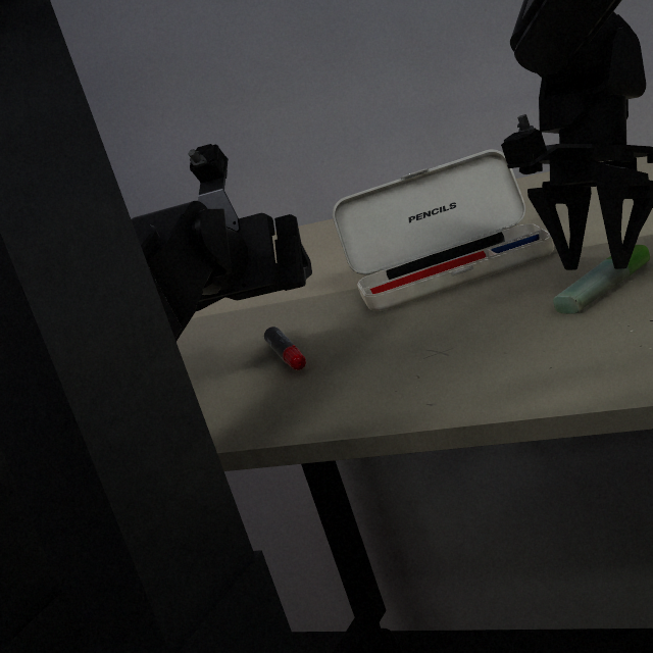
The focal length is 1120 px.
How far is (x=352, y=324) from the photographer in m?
1.121

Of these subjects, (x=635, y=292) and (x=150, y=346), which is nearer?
(x=150, y=346)

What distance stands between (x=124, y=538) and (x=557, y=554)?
1507 mm

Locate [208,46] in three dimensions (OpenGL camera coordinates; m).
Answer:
(-0.181, 0.430, -1.727)

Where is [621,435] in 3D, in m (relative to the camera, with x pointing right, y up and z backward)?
(0.445, -0.164, -1.693)

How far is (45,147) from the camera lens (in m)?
0.406

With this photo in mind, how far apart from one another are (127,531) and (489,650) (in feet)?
5.179

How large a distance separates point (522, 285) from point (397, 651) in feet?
3.428

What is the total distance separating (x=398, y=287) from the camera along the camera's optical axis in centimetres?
112.5

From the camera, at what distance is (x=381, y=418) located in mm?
861

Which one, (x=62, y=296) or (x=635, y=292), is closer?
(x=62, y=296)

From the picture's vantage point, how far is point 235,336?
4.002ft

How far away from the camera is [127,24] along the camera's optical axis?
5.811 feet

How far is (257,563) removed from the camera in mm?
481

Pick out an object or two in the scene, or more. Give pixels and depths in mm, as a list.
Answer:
- white pencil case [434, 211]: 1225 mm
- black marker [277, 343]: 1083 mm

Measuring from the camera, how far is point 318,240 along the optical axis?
61.47 inches

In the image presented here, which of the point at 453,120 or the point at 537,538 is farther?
the point at 537,538

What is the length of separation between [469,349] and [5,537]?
0.532 m
